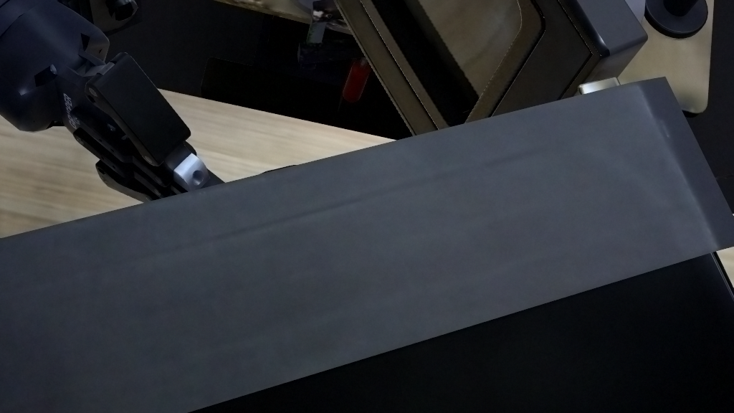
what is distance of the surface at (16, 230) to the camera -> 41.8 inches
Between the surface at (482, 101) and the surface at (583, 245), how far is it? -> 7.8 inches
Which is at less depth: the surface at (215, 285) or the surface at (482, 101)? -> the surface at (215, 285)
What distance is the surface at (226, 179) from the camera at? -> 44.2 inches
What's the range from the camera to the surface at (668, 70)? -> 51.9 inches
